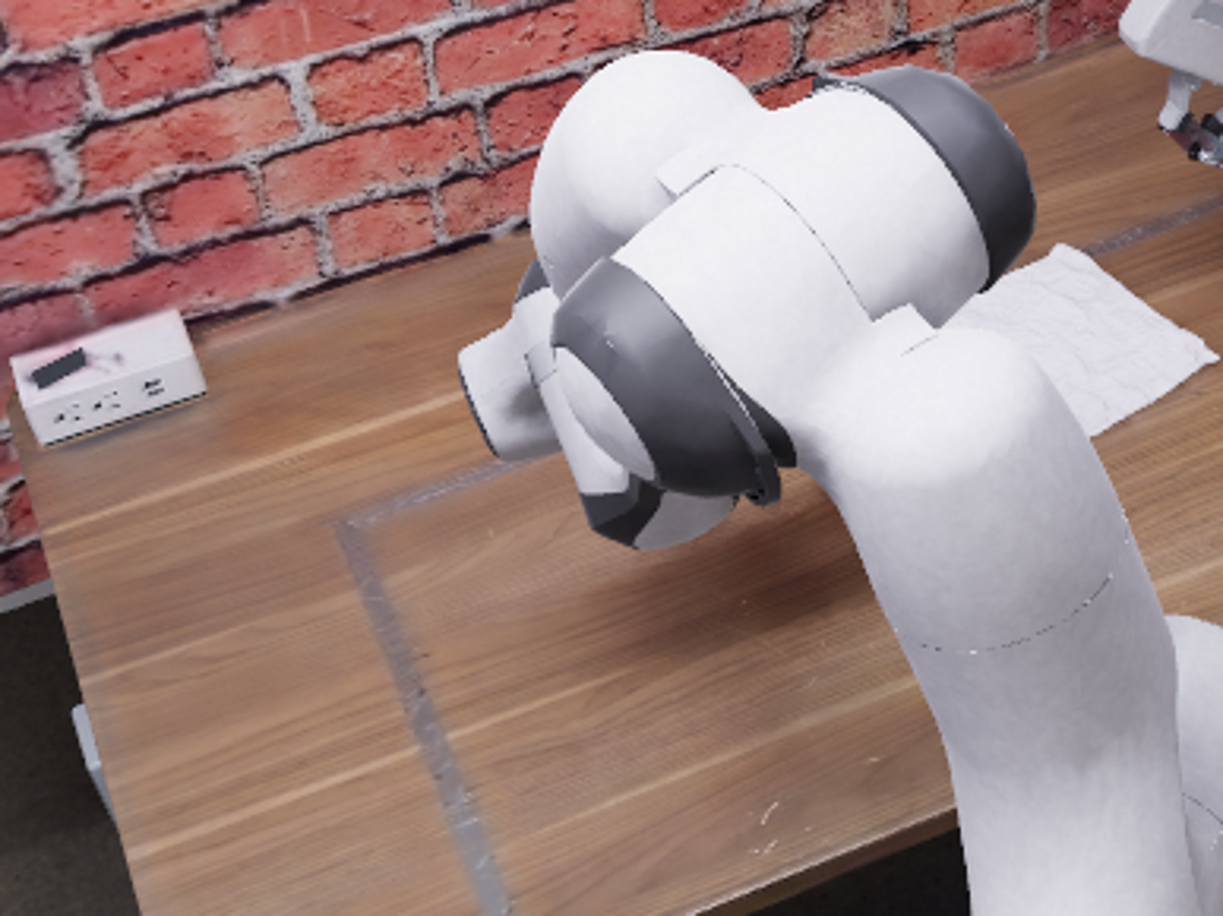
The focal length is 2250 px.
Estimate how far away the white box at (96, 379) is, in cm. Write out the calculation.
Physical size ≈ 13.8 cm
Edges: (22, 403), (192, 348)
Size in pixels = √((192 - 22)² + (403 - 348)²) = 179 px
Depth = focal length · physical size / size in pixels = 2250 · 13.8 / 179 = 173.5 cm
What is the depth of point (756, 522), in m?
1.726
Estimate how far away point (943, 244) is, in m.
0.913
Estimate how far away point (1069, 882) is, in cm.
97.1
